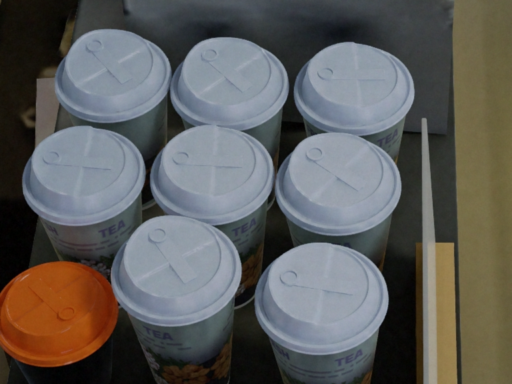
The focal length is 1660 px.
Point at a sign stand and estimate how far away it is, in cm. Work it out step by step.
Location: (432, 269)
Endpoints: (415, 251), (453, 250)
Span in pixels = sqrt((453 - 415)**2 + (251 - 250)**2) = 38 px
Real span ~ 3.0 cm
Distance = focal length * real span / span in pixels = 1660 * 3.0 / 38 = 131.1 cm
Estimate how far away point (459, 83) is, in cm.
297.6
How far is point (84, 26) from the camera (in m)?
1.553
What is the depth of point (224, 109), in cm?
127.2
